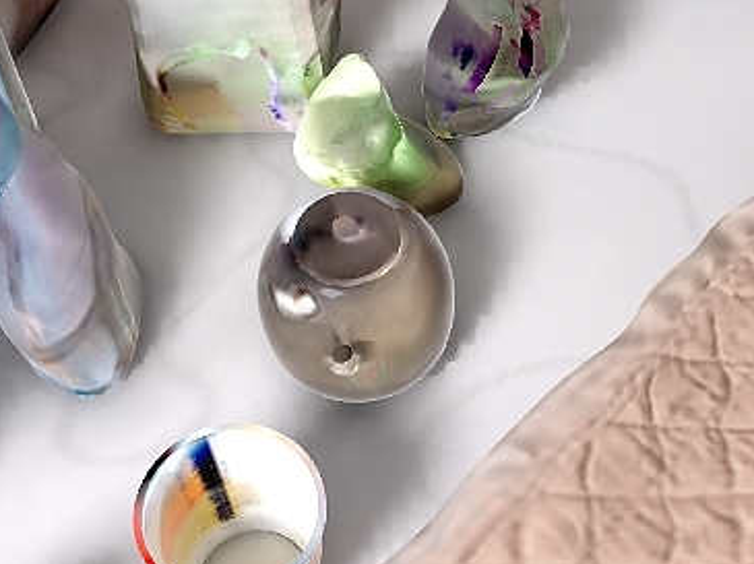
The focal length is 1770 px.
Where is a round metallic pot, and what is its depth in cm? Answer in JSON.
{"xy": [321, 352], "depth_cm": 74.2}
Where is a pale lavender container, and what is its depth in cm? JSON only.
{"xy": [73, 259], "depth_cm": 73.8}
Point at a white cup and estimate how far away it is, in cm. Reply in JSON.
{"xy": [234, 546], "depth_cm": 74.6}
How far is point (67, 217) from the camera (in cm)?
72.8
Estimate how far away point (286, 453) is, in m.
0.693
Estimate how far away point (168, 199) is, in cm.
85.2
